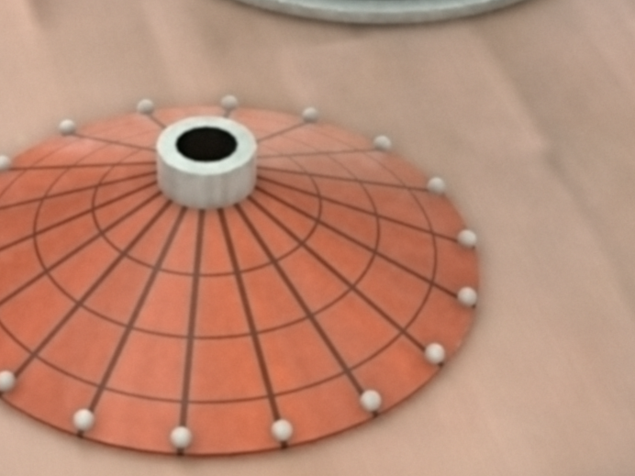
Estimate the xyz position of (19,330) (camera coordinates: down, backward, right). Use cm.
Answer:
(3.3, -74.9, -10.6)

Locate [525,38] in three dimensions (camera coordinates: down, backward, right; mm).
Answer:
(-88, -928, 92)

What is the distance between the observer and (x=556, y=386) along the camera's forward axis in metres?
0.751

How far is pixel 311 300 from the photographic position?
0.749 meters

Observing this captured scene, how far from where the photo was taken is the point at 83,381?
0.731m

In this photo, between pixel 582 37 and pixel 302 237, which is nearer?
pixel 302 237

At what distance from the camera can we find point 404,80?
90.1cm

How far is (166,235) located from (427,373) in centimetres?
10.6

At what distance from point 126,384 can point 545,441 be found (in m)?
0.147

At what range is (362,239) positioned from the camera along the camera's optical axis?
2.547 feet

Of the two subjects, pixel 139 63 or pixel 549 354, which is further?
pixel 139 63

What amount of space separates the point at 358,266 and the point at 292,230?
0.028m

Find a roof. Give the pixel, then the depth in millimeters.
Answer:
(278, 272), 751 millimeters

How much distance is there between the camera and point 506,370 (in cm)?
75.6

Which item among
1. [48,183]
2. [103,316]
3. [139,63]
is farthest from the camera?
[139,63]

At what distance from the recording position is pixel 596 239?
818 millimetres

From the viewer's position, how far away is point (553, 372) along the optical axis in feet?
2.481

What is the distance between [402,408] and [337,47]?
23.1 cm
